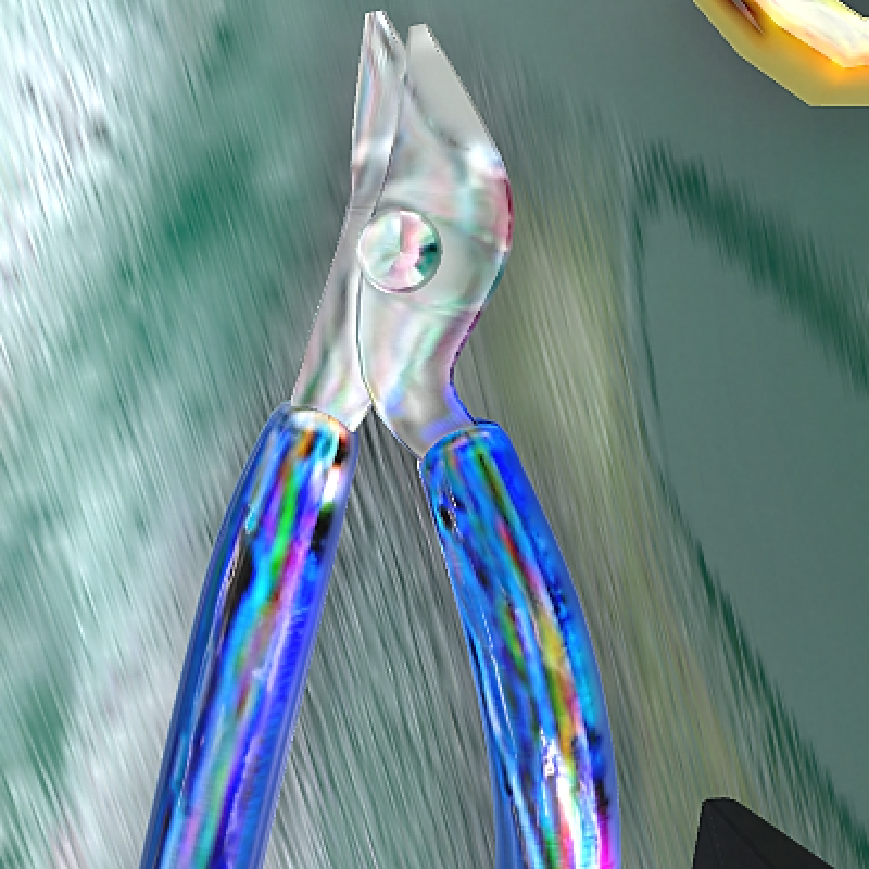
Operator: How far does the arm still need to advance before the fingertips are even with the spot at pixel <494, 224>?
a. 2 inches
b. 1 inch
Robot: b.
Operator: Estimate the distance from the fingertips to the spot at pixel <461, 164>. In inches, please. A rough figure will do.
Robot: 3 inches
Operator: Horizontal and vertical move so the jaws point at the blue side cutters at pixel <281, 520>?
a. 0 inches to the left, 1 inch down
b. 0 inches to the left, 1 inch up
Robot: b.
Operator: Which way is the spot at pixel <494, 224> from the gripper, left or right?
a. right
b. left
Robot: a.
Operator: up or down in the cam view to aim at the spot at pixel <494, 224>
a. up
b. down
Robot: a.
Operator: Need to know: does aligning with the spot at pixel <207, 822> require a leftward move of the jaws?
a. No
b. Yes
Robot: b.
